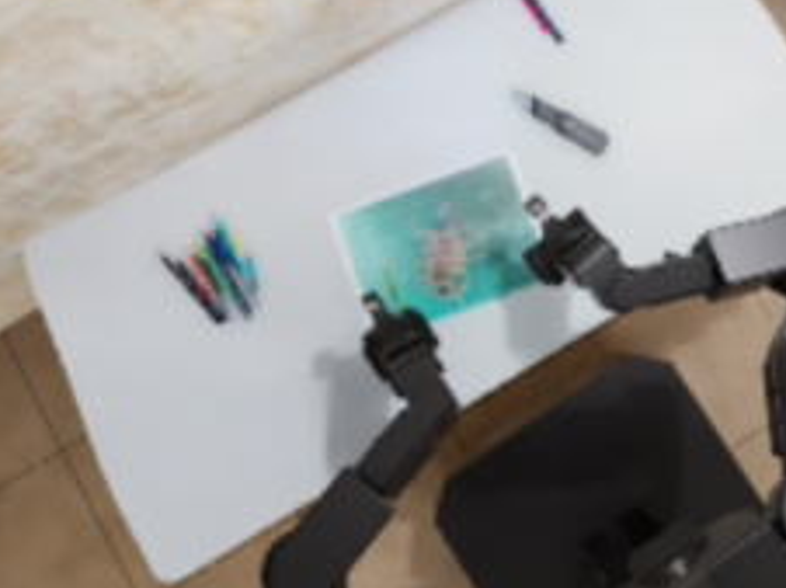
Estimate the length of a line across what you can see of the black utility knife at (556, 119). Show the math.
Real size ≈ 17.8 cm
Opposite edges: (511, 94), (605, 146)
Apparent size = √((605 - 511)² + (146 - 94)²) = 107 px
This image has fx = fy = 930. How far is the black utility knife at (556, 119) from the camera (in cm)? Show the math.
Depth = focal length · real size / apparent size = 930 · 17.8 / 107 = 154.7 cm
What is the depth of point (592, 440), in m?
1.97
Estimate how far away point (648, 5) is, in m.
1.60
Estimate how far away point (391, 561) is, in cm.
214.2
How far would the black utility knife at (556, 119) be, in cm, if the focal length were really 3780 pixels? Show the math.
Depth = focal length · real size / apparent size = 3780 · 17.8 / 107 = 628.8 cm
